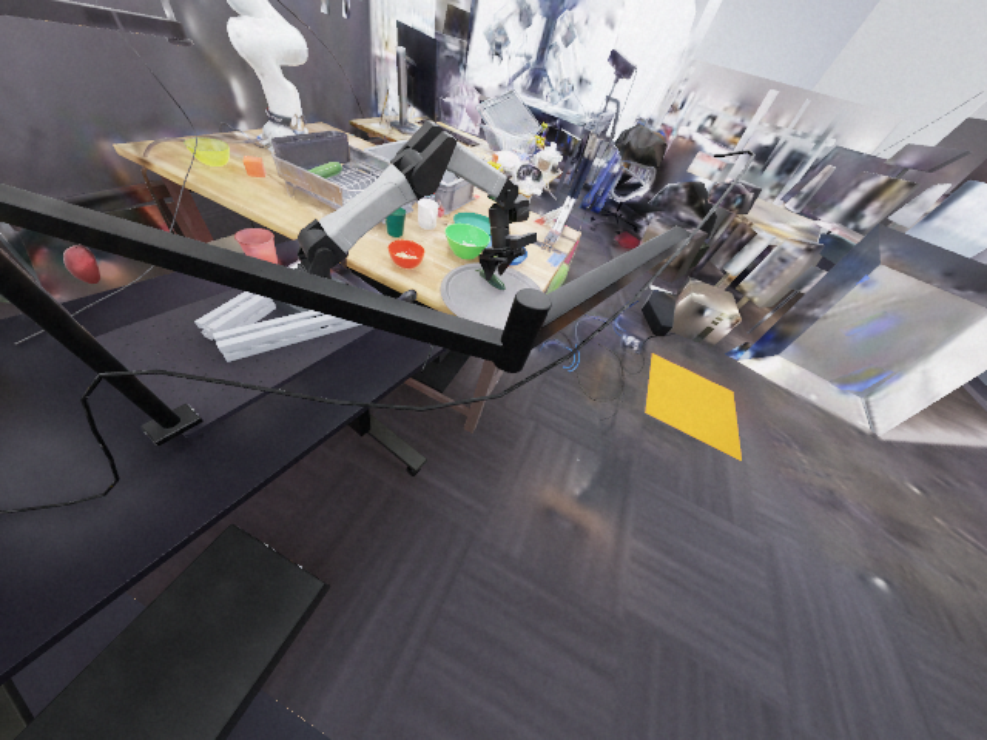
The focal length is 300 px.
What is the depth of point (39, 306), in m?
0.294
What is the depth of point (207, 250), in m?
0.215
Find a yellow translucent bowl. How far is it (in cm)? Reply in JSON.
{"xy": [213, 156], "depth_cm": 104.6}
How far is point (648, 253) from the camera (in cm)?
33.4
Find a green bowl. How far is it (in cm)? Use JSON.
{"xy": [464, 233], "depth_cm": 109.6}
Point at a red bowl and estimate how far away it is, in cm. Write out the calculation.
Location: (412, 250)
Edge pixels: (388, 245), (422, 261)
Apparent span = sqrt((422 - 388)^2 + (261 - 245)^2) = 38 px
Actual span ≈ 11.6 cm
Distance from the camera = focal length * actual span / apparent span = 300 * 11.6 / 38 = 91.6 cm
